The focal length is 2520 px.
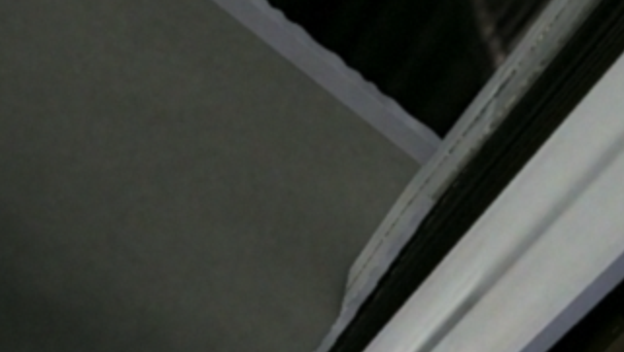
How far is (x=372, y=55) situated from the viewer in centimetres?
157.1

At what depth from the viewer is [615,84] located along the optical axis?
0.599m

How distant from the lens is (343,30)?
1.569 meters

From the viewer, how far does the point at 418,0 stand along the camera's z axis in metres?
1.497

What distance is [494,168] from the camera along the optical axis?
1050mm

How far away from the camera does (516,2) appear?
4.739ft

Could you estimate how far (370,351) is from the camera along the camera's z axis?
2.539 ft

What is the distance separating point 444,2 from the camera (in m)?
1.484

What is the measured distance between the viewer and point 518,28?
146.0 centimetres
